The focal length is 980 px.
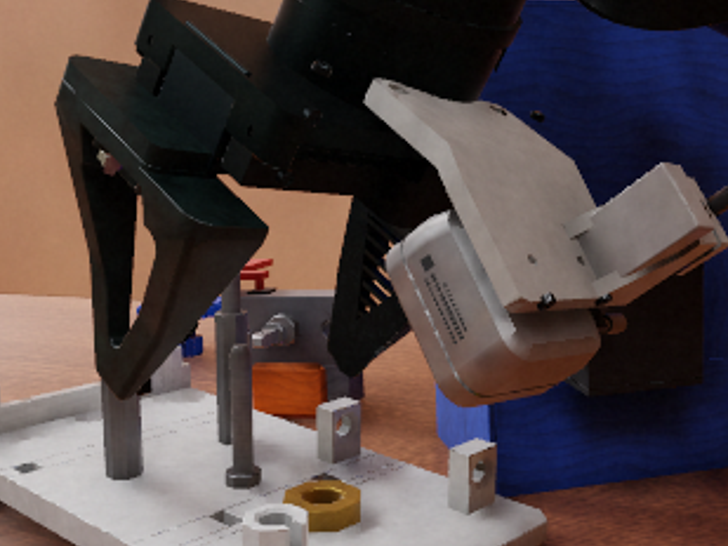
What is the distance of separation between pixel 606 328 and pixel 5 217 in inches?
38.68

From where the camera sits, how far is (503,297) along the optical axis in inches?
7.90

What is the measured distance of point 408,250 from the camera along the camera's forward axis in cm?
21.8

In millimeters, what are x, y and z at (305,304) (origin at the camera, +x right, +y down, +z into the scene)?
(-31, 17, 538)

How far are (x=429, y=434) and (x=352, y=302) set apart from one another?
189mm

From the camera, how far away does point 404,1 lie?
0.231 m

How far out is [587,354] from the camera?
0.728 feet

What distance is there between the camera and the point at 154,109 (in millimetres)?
243

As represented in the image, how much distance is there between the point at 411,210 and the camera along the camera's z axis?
255 millimetres

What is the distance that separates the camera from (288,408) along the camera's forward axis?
21.41 inches

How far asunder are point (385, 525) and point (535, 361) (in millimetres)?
157

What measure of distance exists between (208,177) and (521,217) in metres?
0.075

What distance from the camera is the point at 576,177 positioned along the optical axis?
245 millimetres

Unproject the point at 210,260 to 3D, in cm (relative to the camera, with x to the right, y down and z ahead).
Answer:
(-3.4, -0.3, 22.6)

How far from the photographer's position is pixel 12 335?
869 mm

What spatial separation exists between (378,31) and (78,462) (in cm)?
24.8

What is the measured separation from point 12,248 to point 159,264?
94.7cm

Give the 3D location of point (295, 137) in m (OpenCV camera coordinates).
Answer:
(-0.014, -0.029, 0.218)
